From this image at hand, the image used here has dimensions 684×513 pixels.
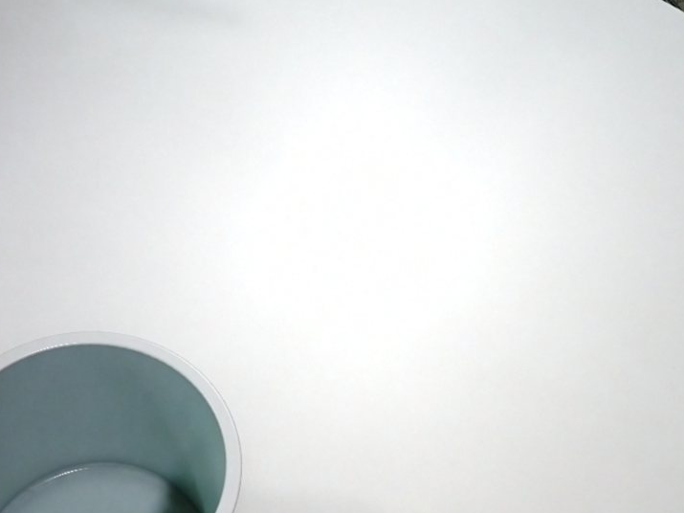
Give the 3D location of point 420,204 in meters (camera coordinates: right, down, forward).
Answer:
(0.035, -0.023, 0.483)

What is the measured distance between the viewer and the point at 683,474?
0.417 metres

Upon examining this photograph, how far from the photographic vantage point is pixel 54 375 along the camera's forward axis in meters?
0.330

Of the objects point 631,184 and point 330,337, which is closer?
point 330,337

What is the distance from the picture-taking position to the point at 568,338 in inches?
17.67

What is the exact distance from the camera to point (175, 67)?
0.514 meters

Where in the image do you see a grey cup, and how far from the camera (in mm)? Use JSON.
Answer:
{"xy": [52, 508], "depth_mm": 371}

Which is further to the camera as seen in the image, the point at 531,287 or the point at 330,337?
the point at 531,287

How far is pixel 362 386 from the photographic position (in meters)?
0.421

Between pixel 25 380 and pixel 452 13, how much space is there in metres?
0.329

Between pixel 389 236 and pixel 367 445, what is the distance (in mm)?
102

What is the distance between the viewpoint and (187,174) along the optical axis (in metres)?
0.475

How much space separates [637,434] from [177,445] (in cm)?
18.4

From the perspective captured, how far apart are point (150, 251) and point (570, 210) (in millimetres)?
190

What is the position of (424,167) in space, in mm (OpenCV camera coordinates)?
(38, -41, 496)

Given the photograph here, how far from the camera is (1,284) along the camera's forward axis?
16.83 inches

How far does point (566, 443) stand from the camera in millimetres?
418

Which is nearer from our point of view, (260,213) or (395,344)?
(395,344)
